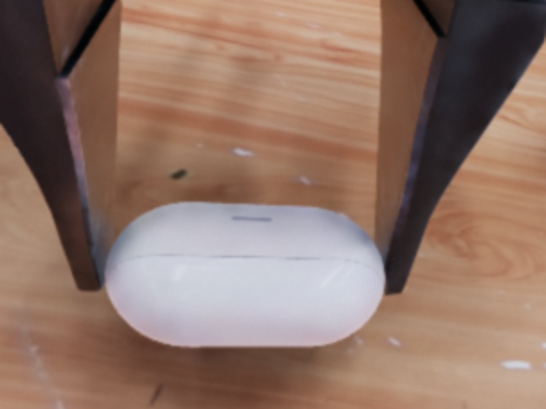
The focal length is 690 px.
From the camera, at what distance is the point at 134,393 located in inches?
7.52

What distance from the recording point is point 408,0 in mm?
169

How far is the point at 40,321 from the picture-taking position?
0.682ft

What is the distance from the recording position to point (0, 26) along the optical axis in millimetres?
140

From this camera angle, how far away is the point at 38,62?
0.472 ft

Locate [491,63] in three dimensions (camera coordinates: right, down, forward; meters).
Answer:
(0.046, -0.030, 0.145)

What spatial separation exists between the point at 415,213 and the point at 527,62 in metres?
0.04

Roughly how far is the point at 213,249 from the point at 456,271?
0.10m

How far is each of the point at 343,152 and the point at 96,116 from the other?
0.12m

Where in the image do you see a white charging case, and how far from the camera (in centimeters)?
(328, 258), 16.5 centimeters

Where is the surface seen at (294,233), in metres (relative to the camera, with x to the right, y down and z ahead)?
(0.006, 0.007, 0.172)

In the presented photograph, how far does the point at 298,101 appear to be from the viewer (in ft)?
0.94

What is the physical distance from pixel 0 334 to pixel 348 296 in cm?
10.3

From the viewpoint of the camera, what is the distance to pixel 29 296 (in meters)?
0.21

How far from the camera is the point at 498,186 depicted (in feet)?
0.84
